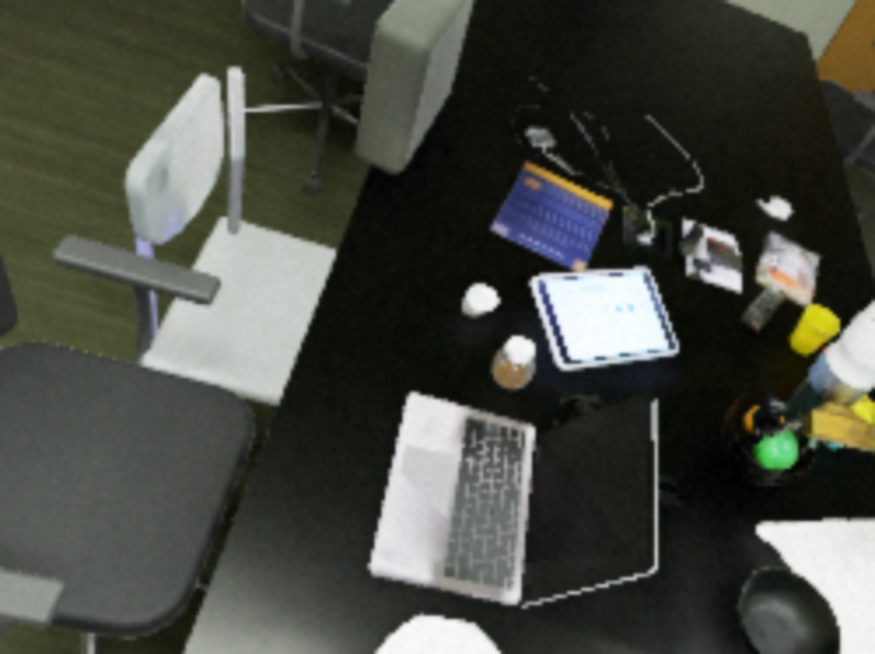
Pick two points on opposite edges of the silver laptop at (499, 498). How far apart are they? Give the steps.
Actual span ≈ 38.9 cm
Edge pixels: (385, 498), (657, 498)
Span in the image = 657 − 385 = 272 px
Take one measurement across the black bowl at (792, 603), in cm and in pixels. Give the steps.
Actual span ≈ 14.9 cm
Edge pixels: (739, 622), (836, 622)
Span in the image = 836 − 739 = 97 px
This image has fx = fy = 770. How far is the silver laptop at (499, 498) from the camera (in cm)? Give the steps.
Distance from the camera = focal length × actual span / span in the image = 770 × 38.9 / 272 = 110.1 cm
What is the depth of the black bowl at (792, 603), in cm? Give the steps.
Distance from the camera = focal length × actual span / span in the image = 770 × 14.9 / 97 = 118.3 cm
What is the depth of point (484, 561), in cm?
110.5
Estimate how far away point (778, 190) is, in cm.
202.2
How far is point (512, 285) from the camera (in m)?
1.477
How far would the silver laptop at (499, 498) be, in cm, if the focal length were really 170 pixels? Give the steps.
Distance from the camera = focal length × actual span / span in the image = 170 × 38.9 / 272 = 24.3 cm
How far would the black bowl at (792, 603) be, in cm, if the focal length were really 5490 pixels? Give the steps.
Distance from the camera = focal length × actual span / span in the image = 5490 × 14.9 / 97 = 843.3 cm
